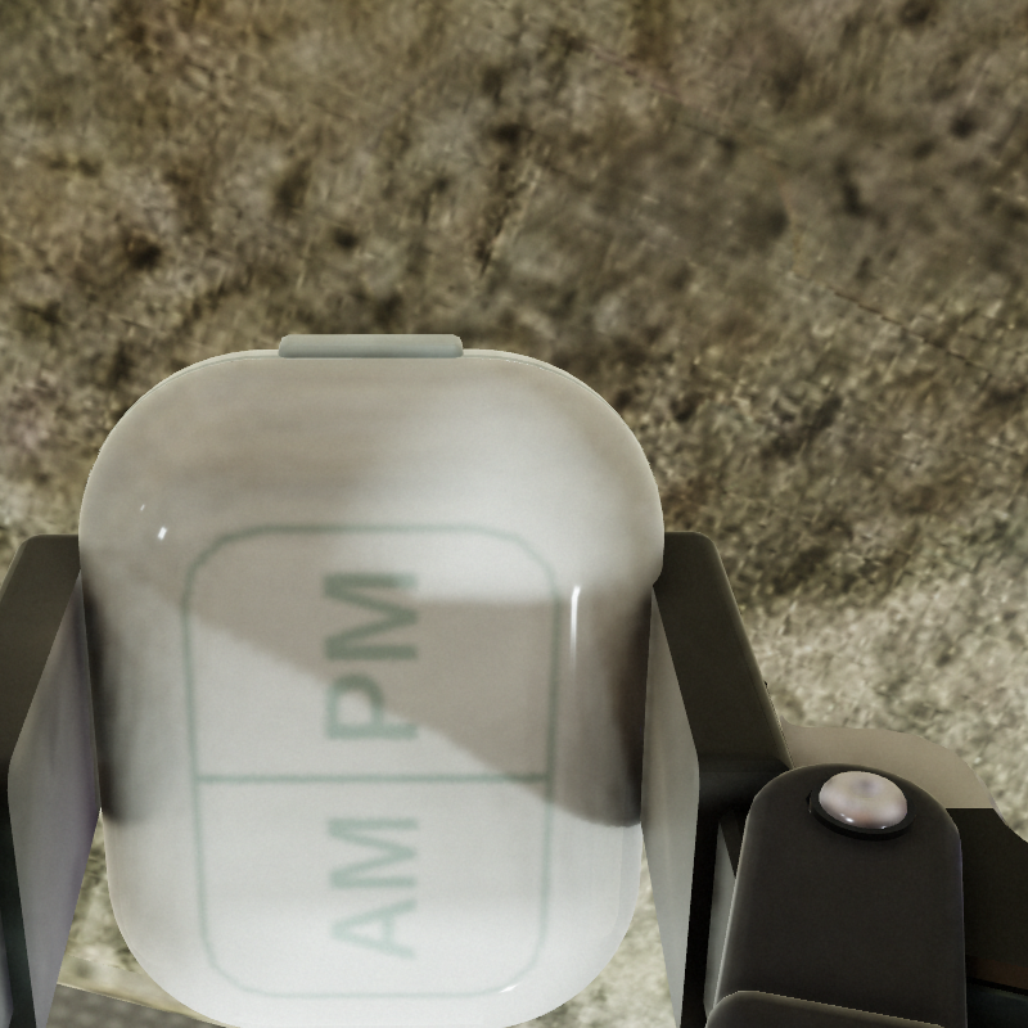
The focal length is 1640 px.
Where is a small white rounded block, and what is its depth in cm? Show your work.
Location: (318, 852)
Edge pixels: (89, 681), (646, 681)
Size in pixels = 646 - 89 = 557 px
True size ~ 4.3 cm
Depth = focal length * true size / size in pixels = 1640 * 4.3 / 557 = 12.7 cm
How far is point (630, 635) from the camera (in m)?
0.124
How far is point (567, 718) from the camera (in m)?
0.124
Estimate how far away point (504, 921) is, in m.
0.131
